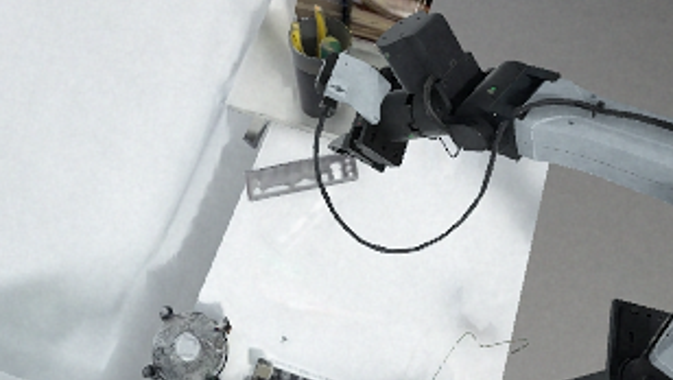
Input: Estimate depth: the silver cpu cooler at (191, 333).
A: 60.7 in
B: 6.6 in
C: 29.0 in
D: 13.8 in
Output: C
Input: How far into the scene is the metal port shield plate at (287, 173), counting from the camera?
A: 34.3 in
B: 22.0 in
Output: A
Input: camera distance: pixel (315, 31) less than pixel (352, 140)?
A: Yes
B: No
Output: B
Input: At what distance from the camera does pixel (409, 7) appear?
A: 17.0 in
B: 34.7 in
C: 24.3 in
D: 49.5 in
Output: B
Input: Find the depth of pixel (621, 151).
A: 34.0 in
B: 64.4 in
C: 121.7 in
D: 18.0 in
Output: D
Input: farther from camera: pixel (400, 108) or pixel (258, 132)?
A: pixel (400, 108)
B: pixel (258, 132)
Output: B
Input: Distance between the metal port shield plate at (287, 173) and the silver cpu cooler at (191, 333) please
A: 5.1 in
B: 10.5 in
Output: B
